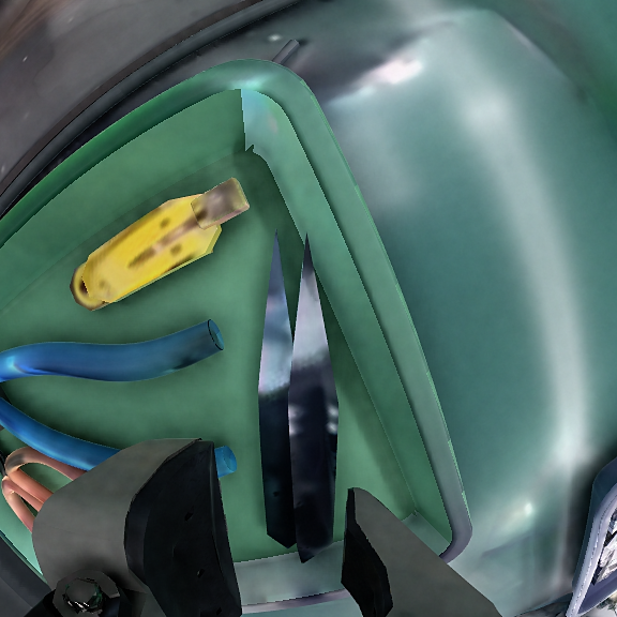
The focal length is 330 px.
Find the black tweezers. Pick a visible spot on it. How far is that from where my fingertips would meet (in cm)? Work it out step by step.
Where the fingertips would meet: pixel (291, 495), depth ≈ 7.6 cm
Black tweezers: pixel (299, 499), depth ≈ 9.1 cm
Forward = object depth - fingertip depth = 9.1 - 7.6 = 1.5 cm
Right of the fingertips ≈ 0.1 cm
Down from the fingertips ≈ 1.1 cm
Straight-line distance = √(forward² + right² + down²) = √(1.5² + 0.1² + 1.1²) = 1.9 cm
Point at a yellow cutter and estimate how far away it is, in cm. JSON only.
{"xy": [179, 224], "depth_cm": 7.3}
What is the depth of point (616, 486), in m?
0.08
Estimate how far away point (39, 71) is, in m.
0.07
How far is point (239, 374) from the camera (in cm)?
9.2
